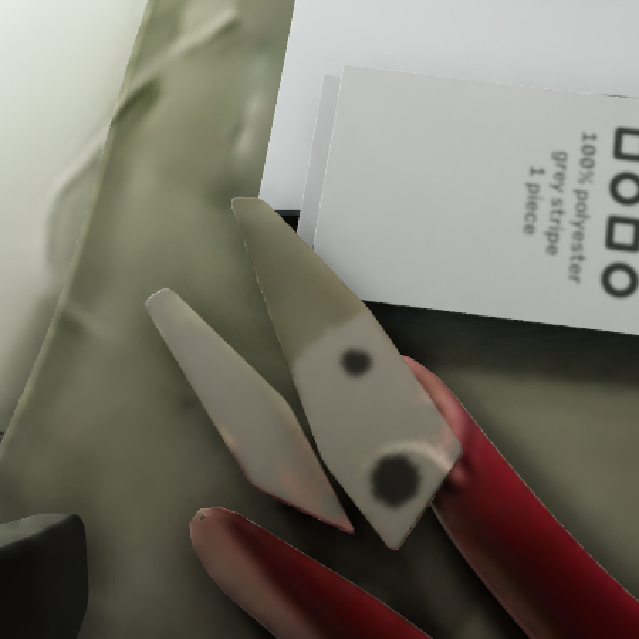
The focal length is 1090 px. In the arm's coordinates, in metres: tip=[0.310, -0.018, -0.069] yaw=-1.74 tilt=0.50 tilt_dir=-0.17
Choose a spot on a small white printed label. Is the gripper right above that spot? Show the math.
Small white printed label: pixel (480, 175)
Where the gripper would land: (439, 572)
Gap right in the picture ≈ 0.005 m
Gap up in the picture ≈ 0.047 m
Picture right, in the arm's axes = (cos(yaw), sin(yaw)) = (cos(-1.74), sin(-1.74)) = (-0.168, -0.986)
Picture up, in the arm's axes = (-sin(yaw), cos(yaw)) = (0.986, -0.168)
Move = gap right * picture right + gap up * picture up = 0.005 * (-0.168, -0.986) + 0.047 * (0.986, -0.168) = (0.046, -0.013) m
New position = tip + move = (0.310, -0.018) + (0.046, -0.013) = (0.356, -0.031) m
Length of the move = sqrt(0.046^2 + (-0.013)^2) = 0.048 m
Lined up (within 0.02 m)? 0.048 >= 0.02, so no
